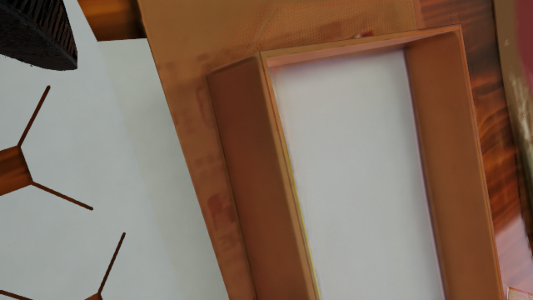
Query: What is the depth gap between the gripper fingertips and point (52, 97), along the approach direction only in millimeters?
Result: ~142 mm
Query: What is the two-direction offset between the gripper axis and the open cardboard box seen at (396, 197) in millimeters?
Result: 146 mm right, then 6 mm down
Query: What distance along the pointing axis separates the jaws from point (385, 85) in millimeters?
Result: ~381 mm
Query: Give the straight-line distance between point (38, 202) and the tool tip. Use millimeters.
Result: ~169 mm
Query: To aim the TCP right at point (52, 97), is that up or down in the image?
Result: up
